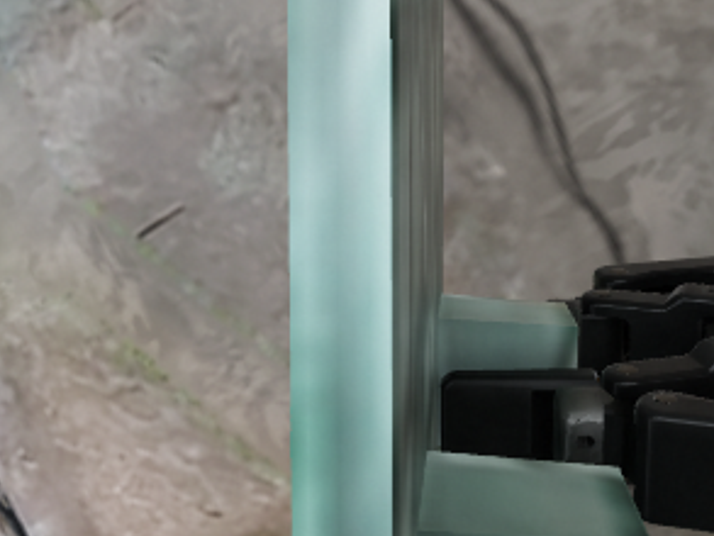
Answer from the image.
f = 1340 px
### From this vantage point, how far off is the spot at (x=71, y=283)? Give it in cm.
73 cm.

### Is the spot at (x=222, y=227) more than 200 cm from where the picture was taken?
No.

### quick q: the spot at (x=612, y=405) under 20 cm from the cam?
No.

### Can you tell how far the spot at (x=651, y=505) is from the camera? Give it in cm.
30 cm.

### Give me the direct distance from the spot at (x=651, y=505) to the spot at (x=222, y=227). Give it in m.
0.41 m.

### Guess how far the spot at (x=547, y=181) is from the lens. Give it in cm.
61 cm.

